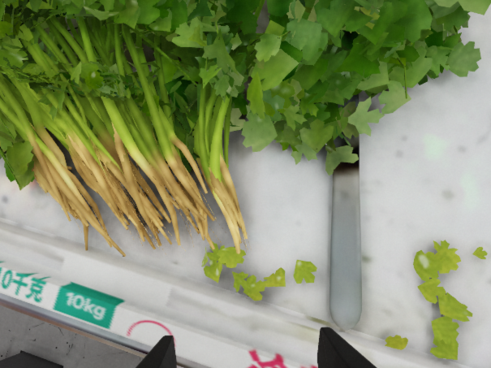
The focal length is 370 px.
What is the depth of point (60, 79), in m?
0.211
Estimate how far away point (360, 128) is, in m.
0.213
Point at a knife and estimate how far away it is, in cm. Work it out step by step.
Pixel: (351, 300)
Edges: (331, 231), (361, 231)
Size in pixels = 361 − 331 = 30 px
True size ≈ 1.7 cm
Depth = focal length × true size ÷ size in pixels = 370 × 1.7 ÷ 30 = 21.0 cm
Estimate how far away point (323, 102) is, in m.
0.212
